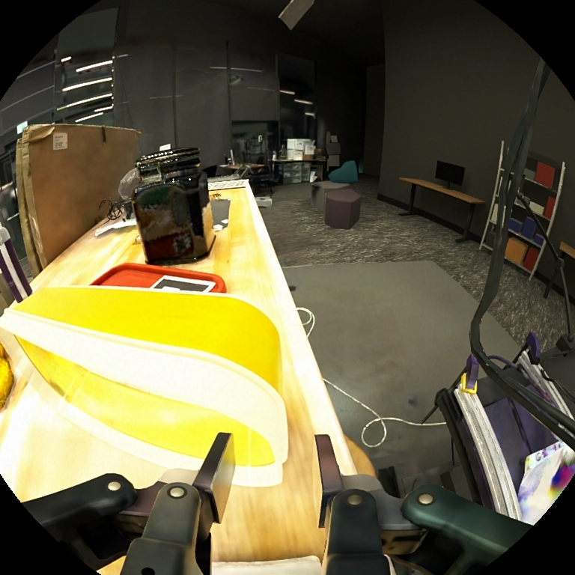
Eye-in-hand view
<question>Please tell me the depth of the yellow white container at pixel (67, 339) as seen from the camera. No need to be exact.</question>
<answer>0.07 meters</answer>
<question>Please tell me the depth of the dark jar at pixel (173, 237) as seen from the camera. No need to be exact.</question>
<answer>0.32 meters</answer>
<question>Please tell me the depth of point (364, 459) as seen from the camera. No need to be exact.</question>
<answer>0.36 meters</answer>
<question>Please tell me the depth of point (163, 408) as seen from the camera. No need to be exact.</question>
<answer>0.15 meters</answer>
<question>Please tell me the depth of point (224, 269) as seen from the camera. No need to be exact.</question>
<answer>0.34 meters</answer>
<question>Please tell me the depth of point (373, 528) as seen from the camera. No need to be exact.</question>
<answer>0.03 meters</answer>
